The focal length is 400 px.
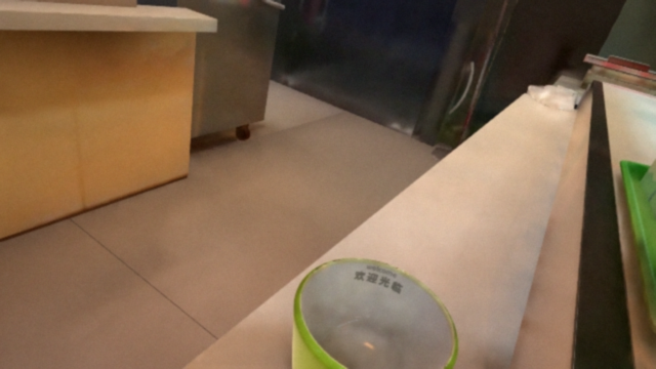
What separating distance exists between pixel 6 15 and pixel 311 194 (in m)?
1.399

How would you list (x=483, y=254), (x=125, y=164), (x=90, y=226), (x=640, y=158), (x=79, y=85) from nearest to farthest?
(x=483, y=254) → (x=640, y=158) → (x=79, y=85) → (x=90, y=226) → (x=125, y=164)

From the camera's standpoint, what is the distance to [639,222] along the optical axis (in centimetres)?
32.4

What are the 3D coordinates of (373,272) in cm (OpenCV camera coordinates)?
(3.6, 6.9, 31.1)

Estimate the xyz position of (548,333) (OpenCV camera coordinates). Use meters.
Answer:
(0.147, 0.099, 0.262)

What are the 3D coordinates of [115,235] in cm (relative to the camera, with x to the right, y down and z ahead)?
(-81.3, 19.4, 151.0)

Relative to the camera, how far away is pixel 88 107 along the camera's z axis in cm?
141.0

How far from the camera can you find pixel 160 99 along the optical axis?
1647mm

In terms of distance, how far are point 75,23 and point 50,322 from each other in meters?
0.869

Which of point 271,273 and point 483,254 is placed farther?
point 271,273

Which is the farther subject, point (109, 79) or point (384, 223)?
point (109, 79)

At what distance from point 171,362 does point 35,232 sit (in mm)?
774

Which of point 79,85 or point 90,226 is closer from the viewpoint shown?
point 79,85

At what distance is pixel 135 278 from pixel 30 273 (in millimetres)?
315

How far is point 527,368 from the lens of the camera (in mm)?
272

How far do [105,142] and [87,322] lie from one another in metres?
0.686

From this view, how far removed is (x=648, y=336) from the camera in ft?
0.748

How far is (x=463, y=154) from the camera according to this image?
785mm

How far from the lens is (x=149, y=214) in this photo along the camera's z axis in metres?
1.661

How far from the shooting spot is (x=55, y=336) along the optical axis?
1106 millimetres

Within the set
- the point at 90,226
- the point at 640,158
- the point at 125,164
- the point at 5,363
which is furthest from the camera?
the point at 125,164

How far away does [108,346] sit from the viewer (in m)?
1.112

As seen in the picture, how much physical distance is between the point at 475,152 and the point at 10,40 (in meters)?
1.308
